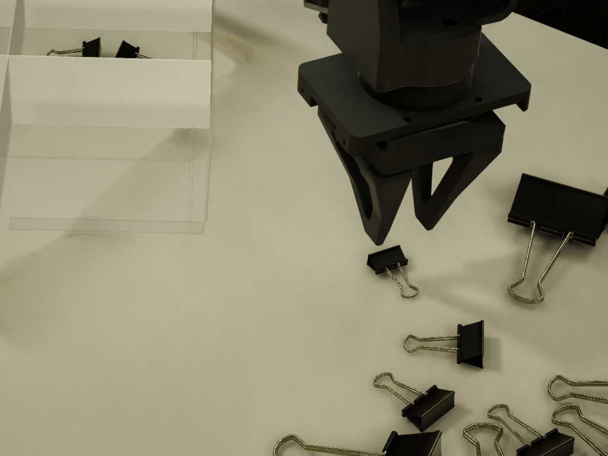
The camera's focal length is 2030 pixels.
The distance of the medium black clip at [473, 346] from the small black clip at [389, 255] is about three inches.
Point [557, 424] appears at a camera distance of forty inches.
In this image, the depth of point [425, 37] is roughly thirty-eight inches.
Point [439, 14] and the extra large black clip at [541, 199] sit about seven inches from each other.
